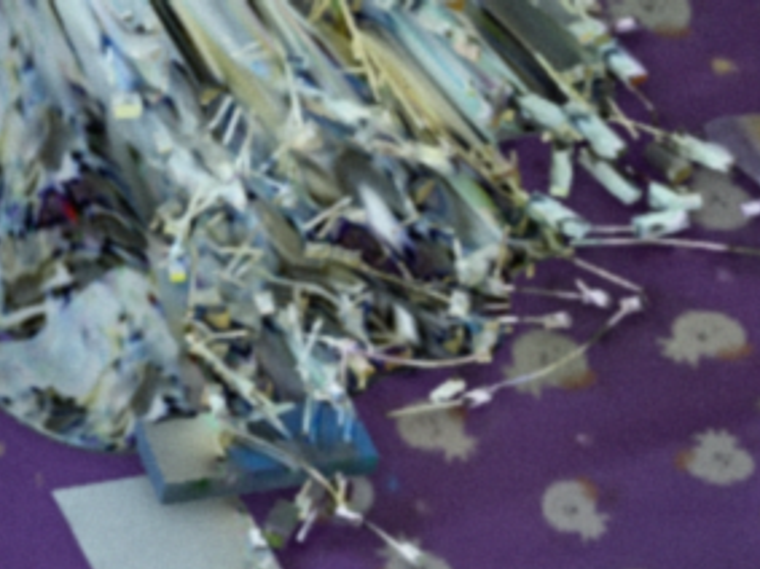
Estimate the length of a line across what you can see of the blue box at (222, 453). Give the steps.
True size ≈ 11.5 cm
Endpoints: (142, 463), (370, 437)
Apparent size = sqrt((370 - 142)^2 + (463 - 437)^2) = 229 px
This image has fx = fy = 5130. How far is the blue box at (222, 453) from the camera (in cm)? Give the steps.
Distance = focal length * true size / apparent size = 5130 * 11.5 / 229 = 257.6 cm
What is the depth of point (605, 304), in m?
2.62
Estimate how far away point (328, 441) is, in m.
2.53
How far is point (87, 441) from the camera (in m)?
2.52
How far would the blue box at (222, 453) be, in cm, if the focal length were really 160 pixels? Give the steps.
Distance = focal length * true size / apparent size = 160 * 11.5 / 229 = 8.0 cm
